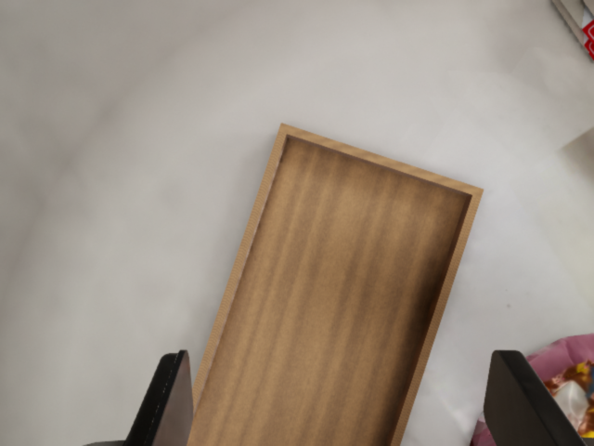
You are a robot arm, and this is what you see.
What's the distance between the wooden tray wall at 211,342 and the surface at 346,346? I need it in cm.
12.3
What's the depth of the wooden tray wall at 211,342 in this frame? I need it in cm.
44.2
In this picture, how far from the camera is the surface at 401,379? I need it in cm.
45.4
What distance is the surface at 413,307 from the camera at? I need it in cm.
45.5
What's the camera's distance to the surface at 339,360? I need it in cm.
45.6
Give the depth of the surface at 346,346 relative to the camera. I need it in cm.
45.6
